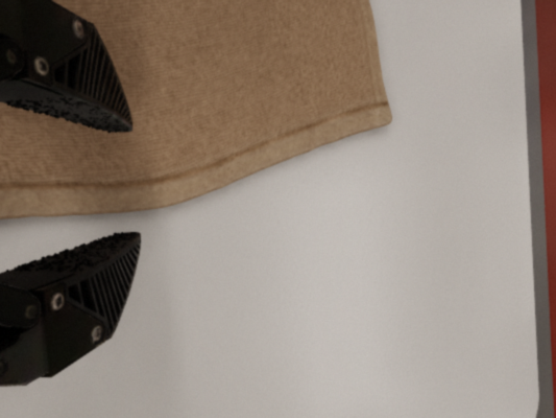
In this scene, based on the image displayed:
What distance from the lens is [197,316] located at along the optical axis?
26.1cm

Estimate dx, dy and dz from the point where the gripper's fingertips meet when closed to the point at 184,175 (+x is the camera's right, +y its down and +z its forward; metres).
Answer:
(0.015, -0.007, 0.047)

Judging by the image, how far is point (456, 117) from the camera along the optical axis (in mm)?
370

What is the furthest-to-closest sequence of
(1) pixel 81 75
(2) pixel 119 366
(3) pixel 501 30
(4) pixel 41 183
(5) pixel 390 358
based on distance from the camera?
1. (3) pixel 501 30
2. (5) pixel 390 358
3. (2) pixel 119 366
4. (4) pixel 41 183
5. (1) pixel 81 75

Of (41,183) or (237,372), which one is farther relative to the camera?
(237,372)

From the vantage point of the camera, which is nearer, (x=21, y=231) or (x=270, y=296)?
(x=21, y=231)

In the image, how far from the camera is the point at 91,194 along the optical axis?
22.7 cm

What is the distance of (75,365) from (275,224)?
0.134 m

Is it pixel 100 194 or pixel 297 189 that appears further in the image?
pixel 297 189

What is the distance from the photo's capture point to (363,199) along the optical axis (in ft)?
1.056

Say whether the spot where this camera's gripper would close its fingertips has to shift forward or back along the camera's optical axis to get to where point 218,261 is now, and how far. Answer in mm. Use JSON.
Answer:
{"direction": "forward", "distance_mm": 64}

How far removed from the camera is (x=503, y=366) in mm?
418

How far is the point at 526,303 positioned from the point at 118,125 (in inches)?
16.43

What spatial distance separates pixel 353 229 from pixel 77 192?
0.180 m

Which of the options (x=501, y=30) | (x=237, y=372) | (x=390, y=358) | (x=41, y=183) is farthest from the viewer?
(x=501, y=30)

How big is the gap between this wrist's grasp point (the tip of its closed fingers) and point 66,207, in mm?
42

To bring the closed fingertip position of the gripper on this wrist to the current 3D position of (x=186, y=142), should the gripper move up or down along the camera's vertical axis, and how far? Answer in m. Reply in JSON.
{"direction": "up", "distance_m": 0.025}

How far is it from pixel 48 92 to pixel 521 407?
1.605ft

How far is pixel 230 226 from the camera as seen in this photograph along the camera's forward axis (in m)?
0.270

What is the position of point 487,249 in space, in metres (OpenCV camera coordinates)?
(0.190, 0.036, 0.399)

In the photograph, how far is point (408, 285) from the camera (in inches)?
13.72

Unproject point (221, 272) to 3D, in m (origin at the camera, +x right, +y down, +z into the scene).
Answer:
(-0.033, 0.038, 0.268)

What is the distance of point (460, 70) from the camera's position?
0.371m

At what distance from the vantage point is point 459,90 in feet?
1.217

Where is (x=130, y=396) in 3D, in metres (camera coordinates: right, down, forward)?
(-0.079, 0.101, 0.244)

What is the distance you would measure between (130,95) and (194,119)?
0.035m

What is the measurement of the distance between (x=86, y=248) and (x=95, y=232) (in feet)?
0.193
